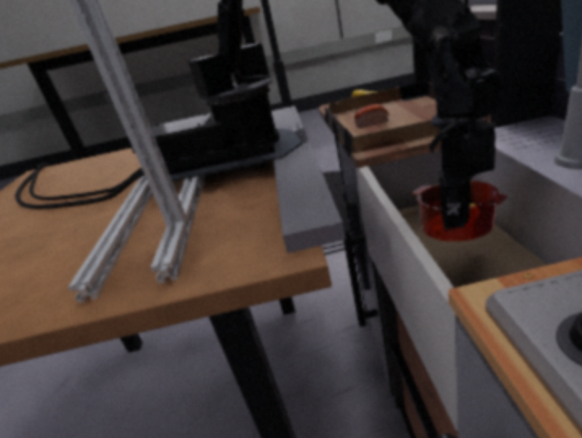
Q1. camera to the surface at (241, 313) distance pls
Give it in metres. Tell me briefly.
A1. Roughly 0.421 metres from the viewpoint.

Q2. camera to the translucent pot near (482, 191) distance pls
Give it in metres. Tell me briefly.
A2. Roughly 0.478 metres from the viewpoint.

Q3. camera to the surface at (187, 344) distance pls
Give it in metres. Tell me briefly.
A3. Roughly 1.169 metres from the viewpoint.

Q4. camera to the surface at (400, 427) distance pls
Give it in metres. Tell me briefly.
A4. Roughly 0.769 metres from the viewpoint.

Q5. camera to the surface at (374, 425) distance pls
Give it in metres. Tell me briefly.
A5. Roughly 0.787 metres from the viewpoint.

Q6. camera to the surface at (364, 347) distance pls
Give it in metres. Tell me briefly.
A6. Roughly 0.992 metres from the viewpoint.

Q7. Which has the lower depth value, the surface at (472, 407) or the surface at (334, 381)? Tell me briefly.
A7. The surface at (472, 407) is the nearer one.

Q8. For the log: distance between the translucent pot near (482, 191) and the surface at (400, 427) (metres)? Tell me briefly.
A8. approx 0.526 metres

